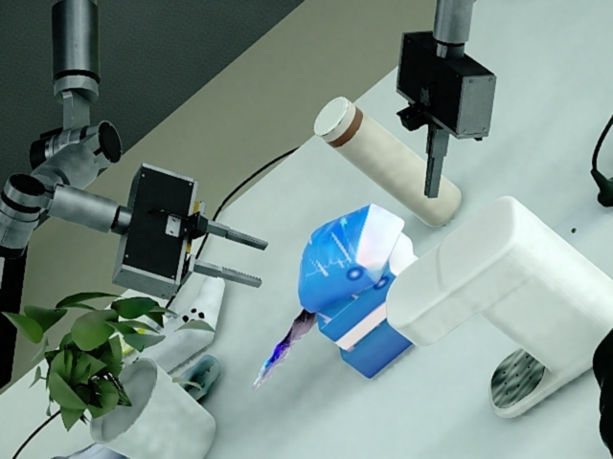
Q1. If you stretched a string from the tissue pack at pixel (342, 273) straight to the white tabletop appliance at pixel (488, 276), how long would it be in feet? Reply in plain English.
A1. The Euclidean distance from the tissue pack at pixel (342, 273) to the white tabletop appliance at pixel (488, 276) measures 1.2 feet.

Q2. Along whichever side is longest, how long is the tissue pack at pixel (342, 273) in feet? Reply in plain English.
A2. The maximum extent of the tissue pack at pixel (342, 273) is roughly 0.5 feet.

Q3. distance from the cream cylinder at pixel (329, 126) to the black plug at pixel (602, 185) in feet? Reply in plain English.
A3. Straight-line distance, the cream cylinder at pixel (329, 126) to the black plug at pixel (602, 185): 1.2 feet.

